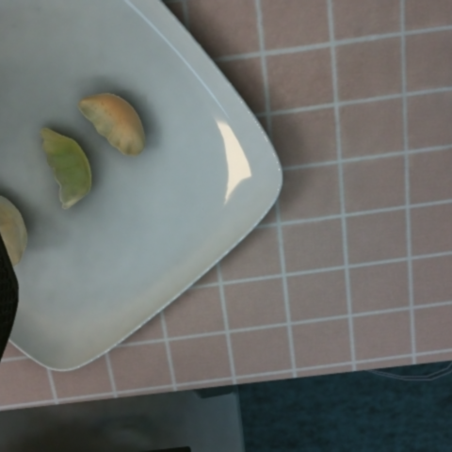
the green dumpling @ x=61, y=157 forward separation from the fingertips along the gripper's axis (cm) = 19
the green dumpling @ x=61, y=157 L/R of the gripper = left
point x=275, y=3 along-axis offset from fingertips (cm) = 27
lateral correction for point x=378, y=280 (cm; positive means right) = 12
forward distance from the gripper tips along the gripper's axis to point x=378, y=280 (cm) = 18
